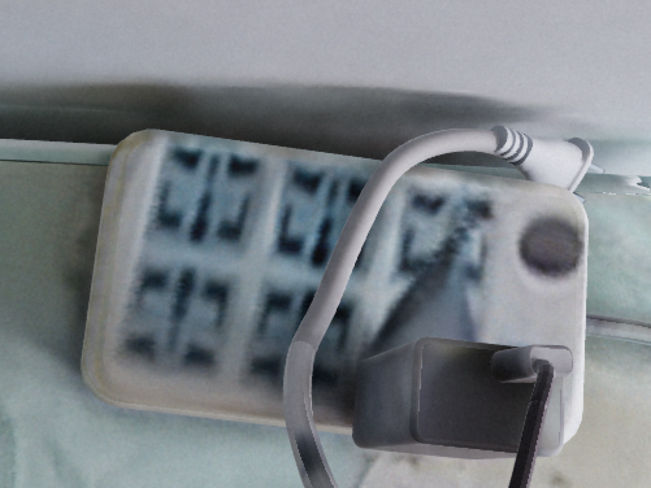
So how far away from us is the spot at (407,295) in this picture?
approximately 15.0 in

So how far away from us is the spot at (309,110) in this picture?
approximately 16.6 in

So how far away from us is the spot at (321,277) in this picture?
approximately 14.8 in

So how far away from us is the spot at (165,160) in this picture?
approximately 14.7 in

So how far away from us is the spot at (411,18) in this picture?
approximately 13.4 in

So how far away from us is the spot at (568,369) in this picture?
approximately 11.6 in

